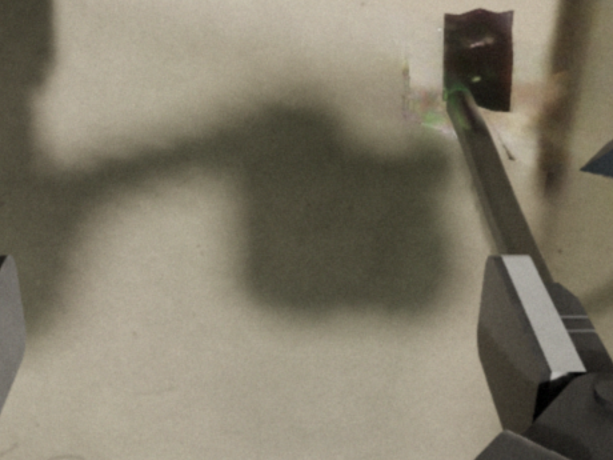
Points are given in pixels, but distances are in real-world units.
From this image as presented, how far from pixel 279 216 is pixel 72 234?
1.024ft

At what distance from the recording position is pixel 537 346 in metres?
0.137

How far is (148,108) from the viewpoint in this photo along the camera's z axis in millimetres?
1266

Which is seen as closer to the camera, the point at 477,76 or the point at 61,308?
the point at 477,76

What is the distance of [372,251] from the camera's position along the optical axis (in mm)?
1394

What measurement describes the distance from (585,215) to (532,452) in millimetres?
1331

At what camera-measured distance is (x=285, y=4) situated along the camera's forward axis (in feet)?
3.951

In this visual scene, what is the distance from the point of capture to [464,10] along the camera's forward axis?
3.999 feet

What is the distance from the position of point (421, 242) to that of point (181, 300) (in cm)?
38.4

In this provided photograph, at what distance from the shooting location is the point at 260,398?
4.995ft

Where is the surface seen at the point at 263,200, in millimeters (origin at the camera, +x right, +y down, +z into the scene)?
(-64, -43, 1343)

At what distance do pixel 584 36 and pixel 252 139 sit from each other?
1.558 ft

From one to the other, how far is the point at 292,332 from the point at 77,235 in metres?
0.372

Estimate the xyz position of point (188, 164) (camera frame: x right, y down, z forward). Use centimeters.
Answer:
(-17.1, -9.4, 131.0)

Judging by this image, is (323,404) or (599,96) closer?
(599,96)

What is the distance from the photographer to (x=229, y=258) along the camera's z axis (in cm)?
138.8

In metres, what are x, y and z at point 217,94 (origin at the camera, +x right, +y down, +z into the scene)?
(-0.123, -0.189, 1.260)

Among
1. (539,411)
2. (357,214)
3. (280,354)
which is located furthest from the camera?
(280,354)

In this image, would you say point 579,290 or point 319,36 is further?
point 579,290

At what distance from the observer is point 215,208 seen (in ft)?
4.417

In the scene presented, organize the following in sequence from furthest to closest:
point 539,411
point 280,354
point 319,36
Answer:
point 280,354, point 319,36, point 539,411

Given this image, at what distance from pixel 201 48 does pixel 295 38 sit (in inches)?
5.01

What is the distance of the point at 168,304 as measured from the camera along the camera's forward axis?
1425 millimetres
